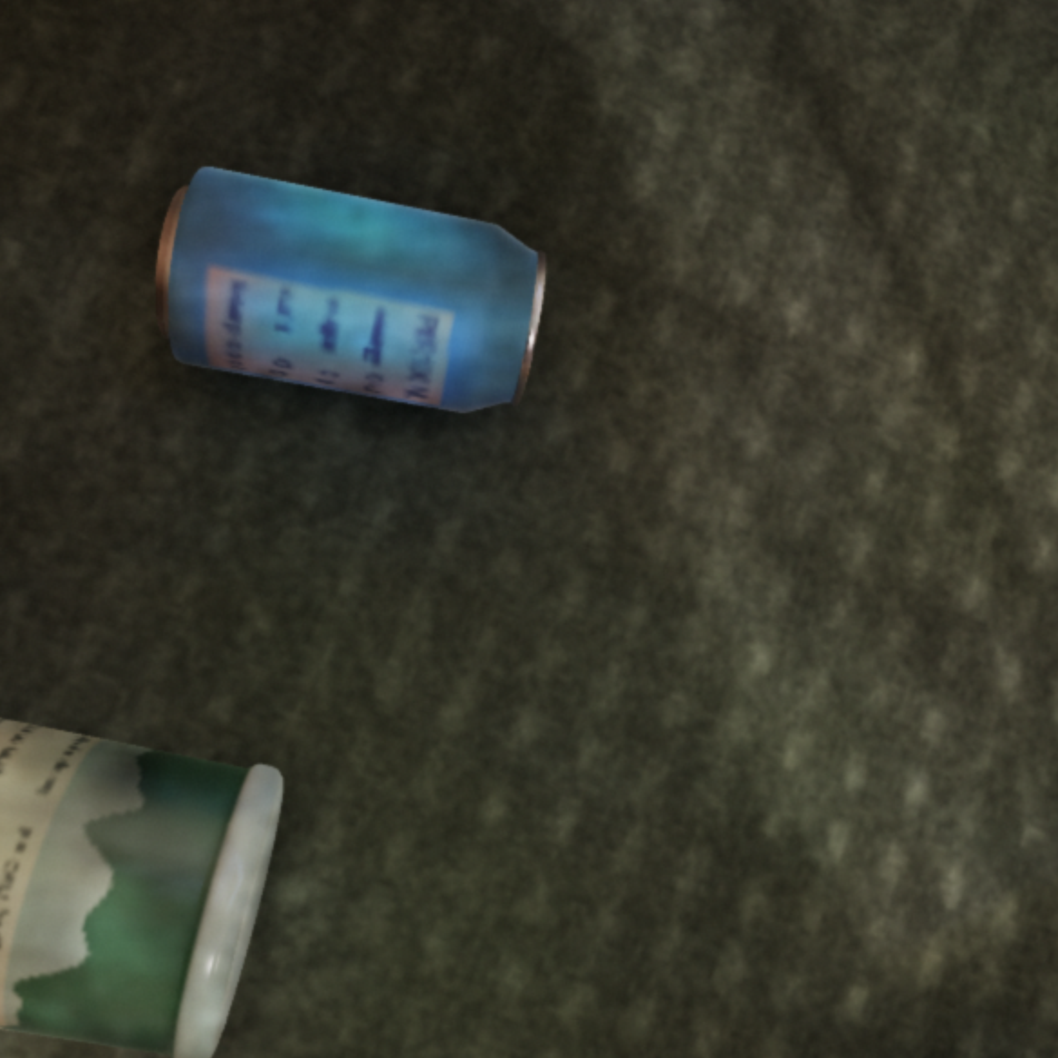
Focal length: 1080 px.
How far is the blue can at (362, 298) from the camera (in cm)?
33.7
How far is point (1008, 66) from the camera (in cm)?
46.3
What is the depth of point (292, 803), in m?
0.383
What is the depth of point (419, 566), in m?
0.399
